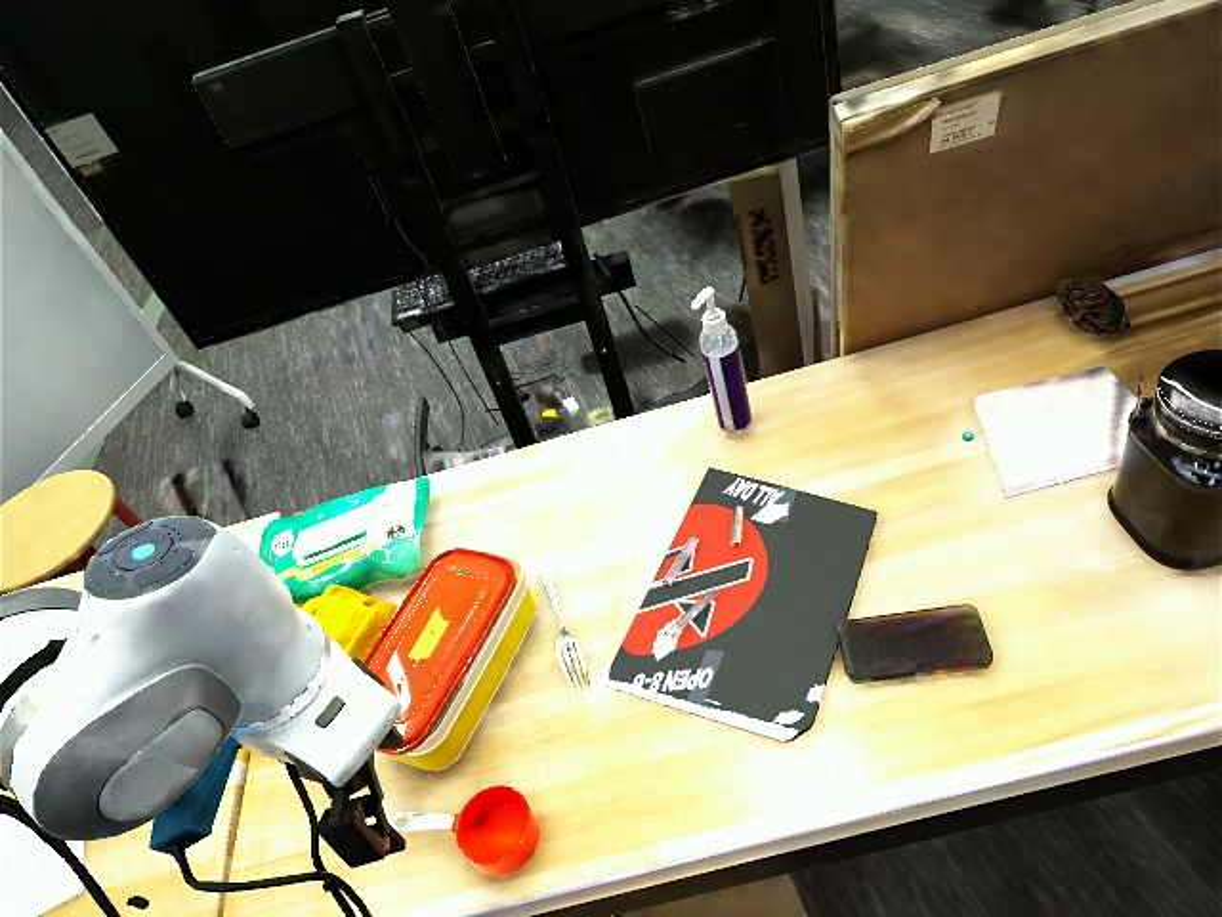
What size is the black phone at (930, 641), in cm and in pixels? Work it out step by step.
True size ≈ 13.8 cm
Opposite edges: (840, 654), (986, 634)
Size in the image = √((986 - 840)² + (654 - 634)²) = 147 px
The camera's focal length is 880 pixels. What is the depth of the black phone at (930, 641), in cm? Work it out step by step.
Distance = focal length · true size / size in the image = 880 · 13.8 / 147 = 82.6 cm
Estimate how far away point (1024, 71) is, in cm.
87.4
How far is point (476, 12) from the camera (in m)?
1.568
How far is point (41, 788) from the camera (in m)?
0.457
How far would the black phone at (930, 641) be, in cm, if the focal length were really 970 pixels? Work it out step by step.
Distance = focal length · true size / size in the image = 970 · 13.8 / 147 = 91.1 cm
